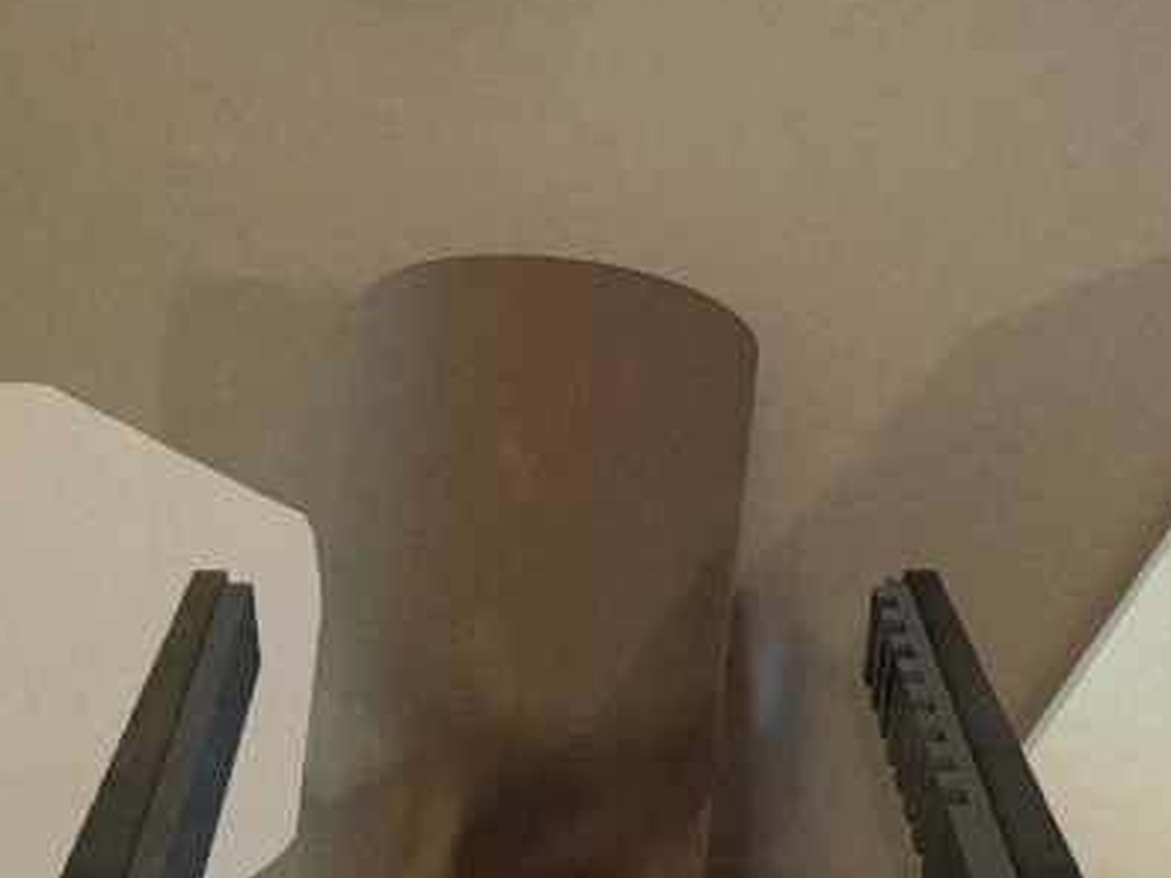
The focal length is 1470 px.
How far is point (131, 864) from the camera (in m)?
0.123
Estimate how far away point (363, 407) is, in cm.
18.7
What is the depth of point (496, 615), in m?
0.167
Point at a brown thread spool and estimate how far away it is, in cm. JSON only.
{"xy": [529, 778], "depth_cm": 16.2}
